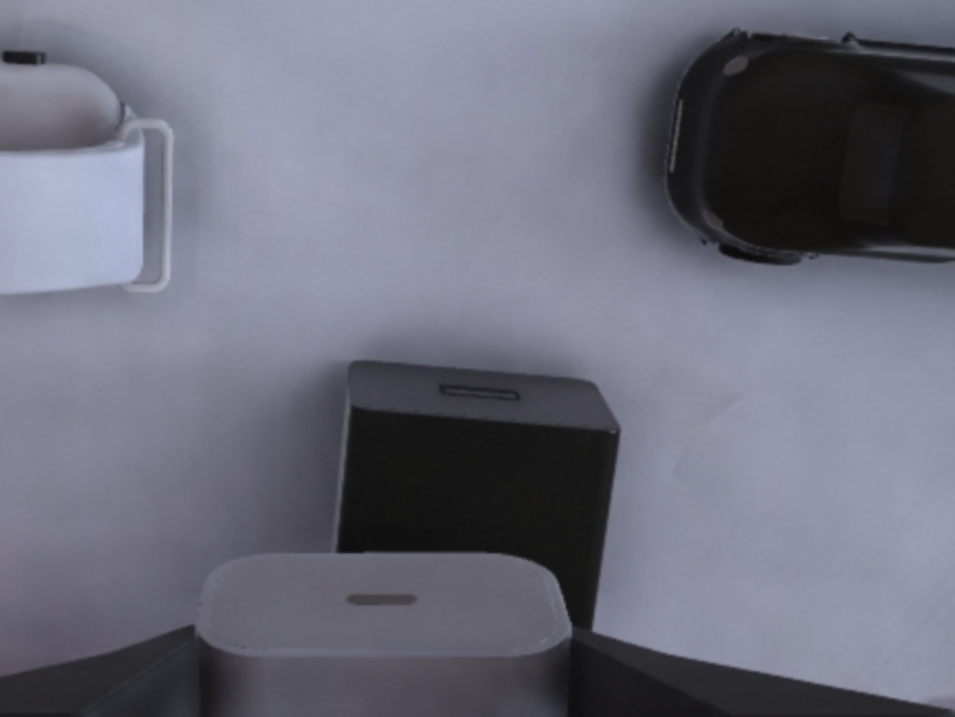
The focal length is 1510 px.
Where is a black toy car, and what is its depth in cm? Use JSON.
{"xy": [815, 181], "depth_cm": 22.2}
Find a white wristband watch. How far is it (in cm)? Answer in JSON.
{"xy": [54, 160], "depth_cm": 20.4}
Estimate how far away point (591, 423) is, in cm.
22.6
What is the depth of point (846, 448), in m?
0.26
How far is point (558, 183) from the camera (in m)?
0.24
